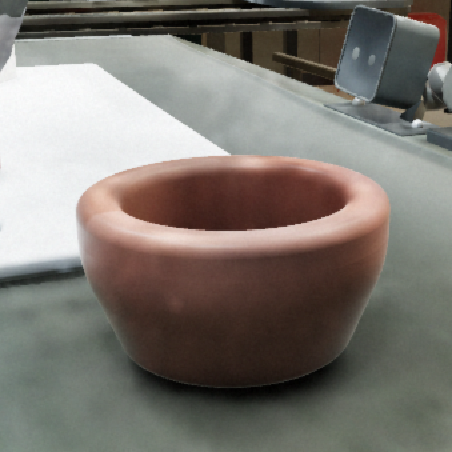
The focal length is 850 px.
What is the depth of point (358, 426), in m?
0.167
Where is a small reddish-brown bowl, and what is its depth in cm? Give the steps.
Location: (274, 250)
Endpoints: (84, 271), (381, 271)
Apparent size = 381 - 84 = 297 px
Real size ≈ 6.1 cm
Depth = focal length · real size / apparent size = 850 · 6.1 / 297 = 17.5 cm
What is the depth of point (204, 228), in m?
0.215
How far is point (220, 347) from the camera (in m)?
0.168
